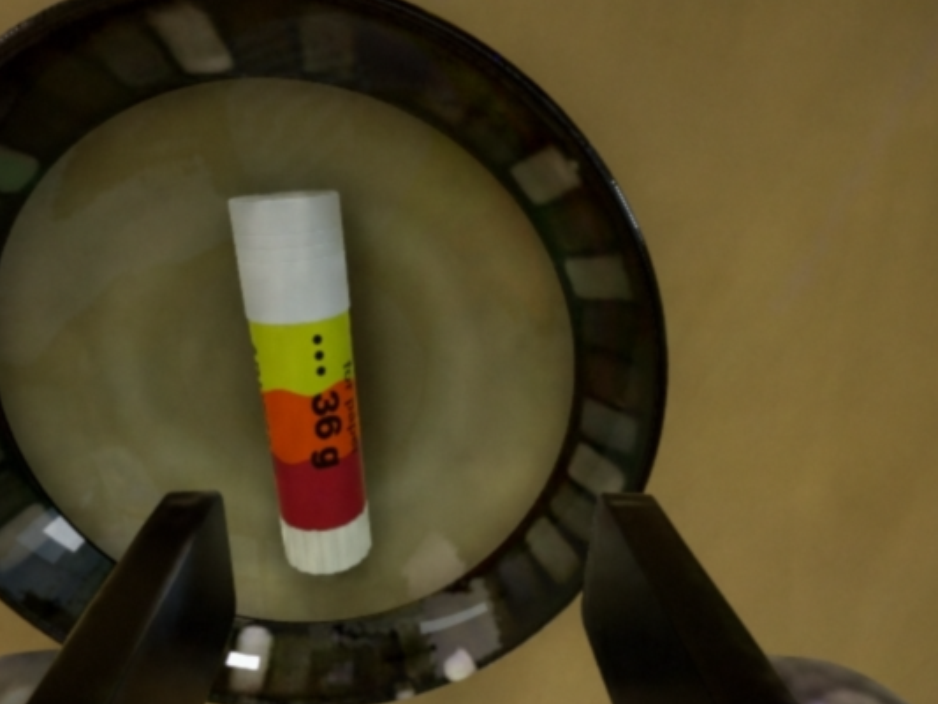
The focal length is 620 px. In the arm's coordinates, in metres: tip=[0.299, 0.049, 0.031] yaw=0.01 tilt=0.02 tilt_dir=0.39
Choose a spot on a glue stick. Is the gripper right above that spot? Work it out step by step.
Glue stick: pixel (321, 419)
Going straight down, the gripper lands at: (398, 317)
Gap right in the image ≈ -0.022 m
Gap up in the image ≈ -0.020 m
Image right, in the arm's axes = (cos(yaw), sin(yaw)) = (cos(0.01), sin(0.01)) = (1.000, 0.010)
Image up, in the arm's axes = (-sin(yaw), cos(yaw)) = (-0.010, 1.000)
Move = gap right · image right + gap up · image up = -0.022 · (1.000, 0.010) + (-0.020) · (-0.010, 1.000) = (-0.022, -0.020) m
Goal = tip + move = (0.299, 0.049) + (-0.022, -0.020) = (0.277, 0.029) m
Distance to move = √((-0.022)² + (-0.020)²) = 0.030 m
Lined up (within 0.02 m)? 0.030 ≥ 0.02, so no
